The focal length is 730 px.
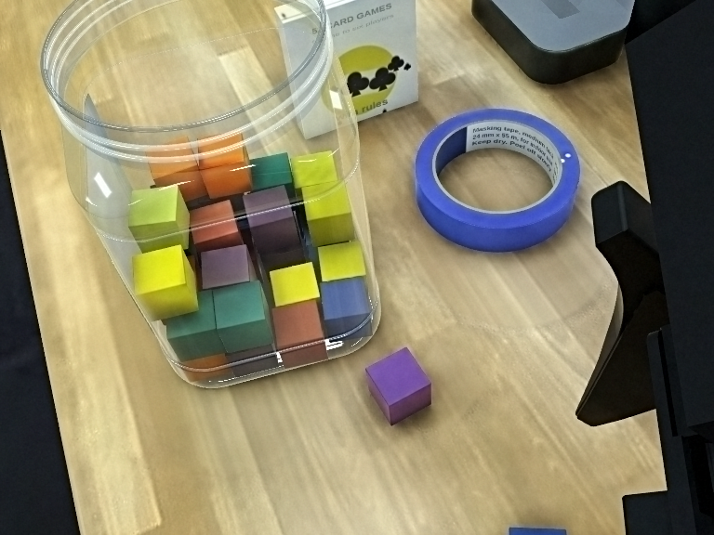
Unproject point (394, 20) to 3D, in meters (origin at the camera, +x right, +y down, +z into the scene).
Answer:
(0.024, -0.159, 0.474)

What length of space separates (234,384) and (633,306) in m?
0.247

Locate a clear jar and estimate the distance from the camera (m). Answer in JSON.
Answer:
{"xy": [133, 101], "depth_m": 0.392}

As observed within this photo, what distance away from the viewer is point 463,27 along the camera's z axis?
583 millimetres

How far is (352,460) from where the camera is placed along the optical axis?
0.383 meters

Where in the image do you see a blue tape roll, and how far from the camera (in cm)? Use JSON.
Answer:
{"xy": [427, 169], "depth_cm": 46.4}

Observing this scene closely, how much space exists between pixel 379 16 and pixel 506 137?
11.6 cm

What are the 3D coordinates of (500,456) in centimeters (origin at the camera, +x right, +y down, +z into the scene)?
(7.4, 9.7, 37.8)

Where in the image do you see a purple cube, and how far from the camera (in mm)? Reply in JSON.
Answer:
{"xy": [388, 377], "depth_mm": 380}

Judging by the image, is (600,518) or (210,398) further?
(210,398)

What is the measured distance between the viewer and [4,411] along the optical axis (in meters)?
1.253

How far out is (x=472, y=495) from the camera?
367 mm

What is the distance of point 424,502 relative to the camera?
0.367m

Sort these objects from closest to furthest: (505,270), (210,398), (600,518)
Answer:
(600,518) < (210,398) < (505,270)

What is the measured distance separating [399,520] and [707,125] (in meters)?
0.276

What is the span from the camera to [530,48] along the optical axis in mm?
520

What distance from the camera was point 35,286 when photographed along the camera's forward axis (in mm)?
467

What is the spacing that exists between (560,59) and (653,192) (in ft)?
1.334

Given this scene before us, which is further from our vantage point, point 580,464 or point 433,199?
point 433,199

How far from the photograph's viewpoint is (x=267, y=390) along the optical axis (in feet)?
1.347
